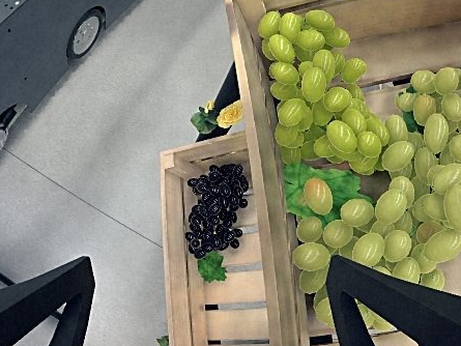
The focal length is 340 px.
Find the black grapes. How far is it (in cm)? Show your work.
Position in the image: (231, 195)
Edge pixels: (212, 280), (219, 167)
Apparent size = sqrt((219 - 212)^2 + (280 - 167)^2) = 113 px
Real size ≈ 22.3 cm
Depth = focal length * real size / apparent size = 340 * 22.3 / 113 = 67.1 cm
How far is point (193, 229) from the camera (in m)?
0.645
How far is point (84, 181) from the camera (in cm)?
103.9
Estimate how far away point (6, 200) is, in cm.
95.5
